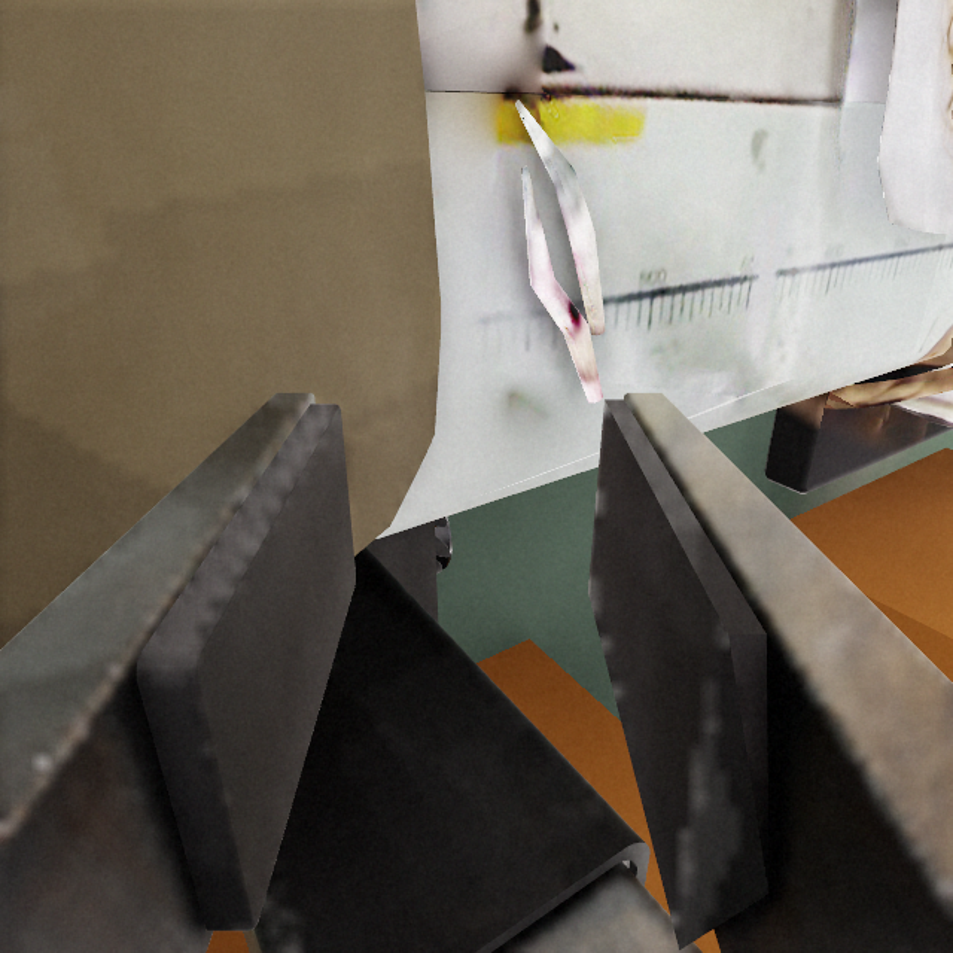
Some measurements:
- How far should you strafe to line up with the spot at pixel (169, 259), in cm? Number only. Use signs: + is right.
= -6.3
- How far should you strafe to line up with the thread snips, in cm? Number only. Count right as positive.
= 2.4
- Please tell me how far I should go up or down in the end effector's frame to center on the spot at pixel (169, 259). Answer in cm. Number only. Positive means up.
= 1.6
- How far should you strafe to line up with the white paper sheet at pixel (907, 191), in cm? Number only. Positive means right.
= 15.9
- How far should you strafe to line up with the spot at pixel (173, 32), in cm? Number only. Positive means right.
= -5.6
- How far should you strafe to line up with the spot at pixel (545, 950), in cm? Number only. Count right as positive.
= 2.4
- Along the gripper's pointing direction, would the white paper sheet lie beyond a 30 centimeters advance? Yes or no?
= no
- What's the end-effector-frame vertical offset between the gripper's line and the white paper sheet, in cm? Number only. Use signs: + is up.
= 2.4
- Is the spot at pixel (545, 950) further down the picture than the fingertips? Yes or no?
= yes
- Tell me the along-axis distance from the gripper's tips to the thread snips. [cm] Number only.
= 12.4
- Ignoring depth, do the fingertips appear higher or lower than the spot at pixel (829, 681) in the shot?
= higher
